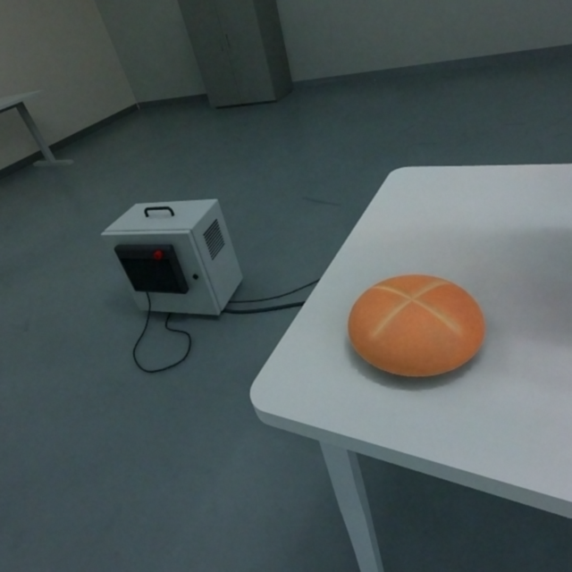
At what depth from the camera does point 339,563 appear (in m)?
0.991

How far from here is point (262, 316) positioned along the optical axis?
1774mm

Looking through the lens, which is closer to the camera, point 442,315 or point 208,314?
point 442,315

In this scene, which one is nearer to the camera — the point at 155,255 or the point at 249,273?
the point at 155,255

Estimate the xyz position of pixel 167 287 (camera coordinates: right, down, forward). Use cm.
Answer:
(-48.6, 0.6, 172.6)

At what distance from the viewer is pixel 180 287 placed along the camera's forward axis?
169.9 cm

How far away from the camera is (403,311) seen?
1.465 feet

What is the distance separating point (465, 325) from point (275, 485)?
93.3 cm

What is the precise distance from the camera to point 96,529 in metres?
1.192

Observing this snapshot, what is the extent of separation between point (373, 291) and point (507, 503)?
849 mm

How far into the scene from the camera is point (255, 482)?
3.930 ft

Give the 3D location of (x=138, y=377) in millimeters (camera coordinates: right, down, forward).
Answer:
(-581, 360, 1650)

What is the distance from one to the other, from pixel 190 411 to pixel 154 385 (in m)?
0.228

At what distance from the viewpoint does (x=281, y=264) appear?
2.054 m

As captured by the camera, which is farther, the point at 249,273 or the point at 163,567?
the point at 249,273

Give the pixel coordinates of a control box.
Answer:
(160, 262)

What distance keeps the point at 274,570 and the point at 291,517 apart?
0.417 ft

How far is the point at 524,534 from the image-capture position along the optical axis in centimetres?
95.3
